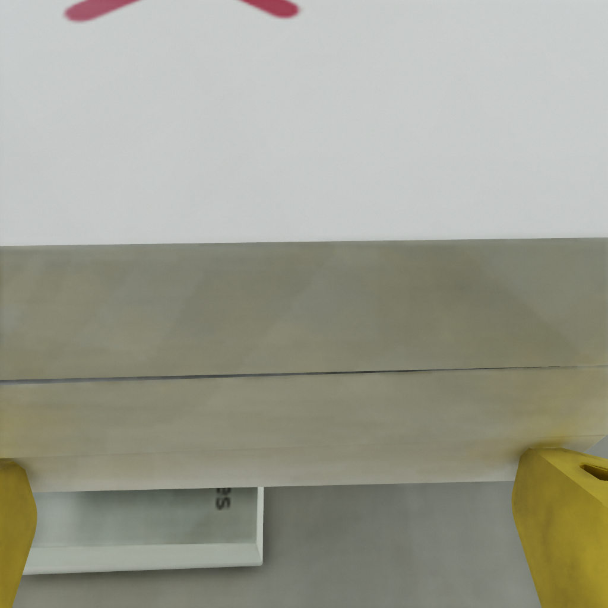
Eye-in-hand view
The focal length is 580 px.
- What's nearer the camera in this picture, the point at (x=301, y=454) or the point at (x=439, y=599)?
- the point at (x=301, y=454)
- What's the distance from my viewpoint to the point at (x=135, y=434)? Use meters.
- 0.077 meters
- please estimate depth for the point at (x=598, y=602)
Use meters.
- 0.073 meters
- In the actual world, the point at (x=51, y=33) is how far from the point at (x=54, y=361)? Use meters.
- 0.034 meters
